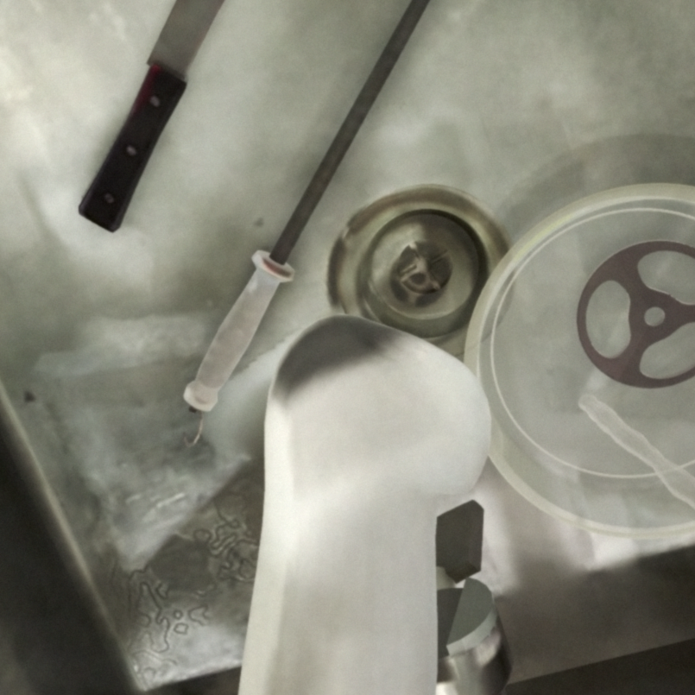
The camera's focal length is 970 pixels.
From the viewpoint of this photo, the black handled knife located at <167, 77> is 62 cm away.
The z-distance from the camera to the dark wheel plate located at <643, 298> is 65 cm.
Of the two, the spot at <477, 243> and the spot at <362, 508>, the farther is the spot at <477, 243>.
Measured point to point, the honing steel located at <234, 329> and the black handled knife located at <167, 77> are 17 cm apart.
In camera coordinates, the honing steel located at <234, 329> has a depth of 66 cm.
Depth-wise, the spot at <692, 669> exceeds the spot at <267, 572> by 53 cm.
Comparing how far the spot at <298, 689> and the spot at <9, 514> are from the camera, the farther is the spot at <9, 514>.
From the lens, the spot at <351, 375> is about 14 cm away.
